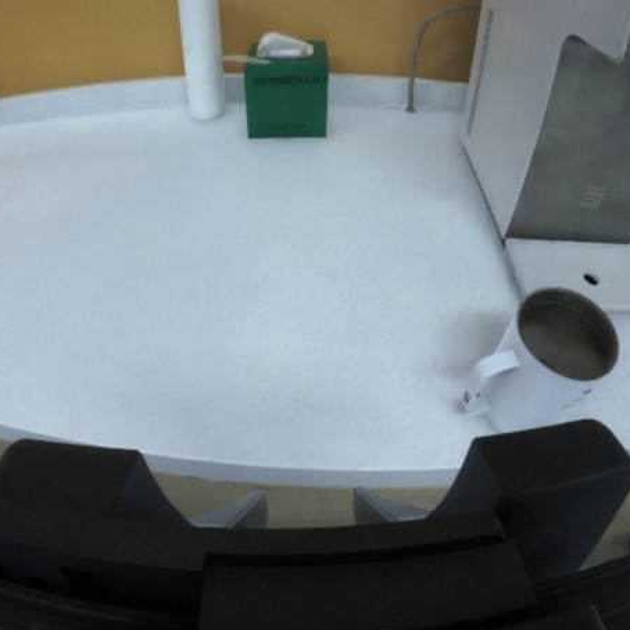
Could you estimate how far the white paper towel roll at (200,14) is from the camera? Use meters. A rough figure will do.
approx. 0.52 m
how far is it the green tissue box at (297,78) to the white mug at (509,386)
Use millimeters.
approx. 473 mm
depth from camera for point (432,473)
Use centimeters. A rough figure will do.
approx. 33 cm
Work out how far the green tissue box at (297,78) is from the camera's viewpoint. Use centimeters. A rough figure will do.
approx. 55 cm
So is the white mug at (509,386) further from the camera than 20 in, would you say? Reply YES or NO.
NO
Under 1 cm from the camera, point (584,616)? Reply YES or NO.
NO
